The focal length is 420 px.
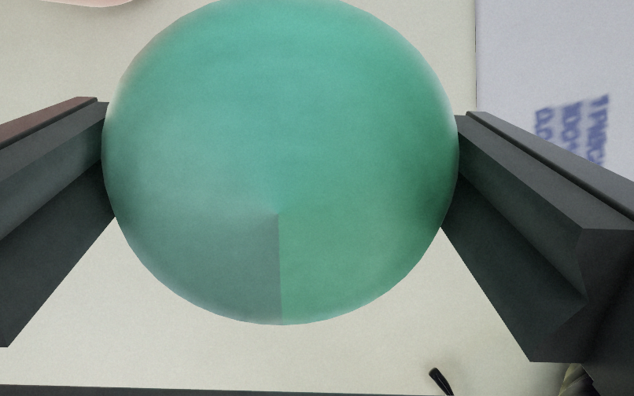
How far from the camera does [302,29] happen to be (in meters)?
0.065

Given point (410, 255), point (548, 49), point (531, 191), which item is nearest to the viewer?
point (531, 191)

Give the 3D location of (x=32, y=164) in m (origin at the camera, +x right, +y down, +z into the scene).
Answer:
(-0.041, -0.005, 0.058)

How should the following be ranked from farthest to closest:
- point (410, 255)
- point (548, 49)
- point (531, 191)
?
point (548, 49) > point (410, 255) > point (531, 191)

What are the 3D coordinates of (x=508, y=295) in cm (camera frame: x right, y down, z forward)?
(2.9, 1.5, 6.6)

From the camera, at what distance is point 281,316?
8.6cm

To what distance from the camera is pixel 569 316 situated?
0.184ft

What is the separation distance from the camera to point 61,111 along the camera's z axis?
8.1 cm

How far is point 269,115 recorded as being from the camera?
66 mm

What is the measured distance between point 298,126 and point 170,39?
1.04 inches

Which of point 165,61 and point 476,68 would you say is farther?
point 476,68

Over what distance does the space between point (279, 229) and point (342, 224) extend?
0.036ft

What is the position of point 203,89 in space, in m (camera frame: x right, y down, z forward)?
(-0.018, -0.017, 0.066)

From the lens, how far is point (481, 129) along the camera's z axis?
90 mm

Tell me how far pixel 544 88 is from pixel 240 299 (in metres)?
0.232

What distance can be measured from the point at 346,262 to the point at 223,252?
0.022 meters

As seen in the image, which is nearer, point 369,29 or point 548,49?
point 369,29

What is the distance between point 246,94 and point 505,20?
213 mm

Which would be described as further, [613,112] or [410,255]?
[613,112]

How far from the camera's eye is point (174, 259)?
7.8 cm

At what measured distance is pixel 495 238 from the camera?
0.075m

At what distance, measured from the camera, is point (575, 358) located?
0.059 m

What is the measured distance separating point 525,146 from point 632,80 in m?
0.226
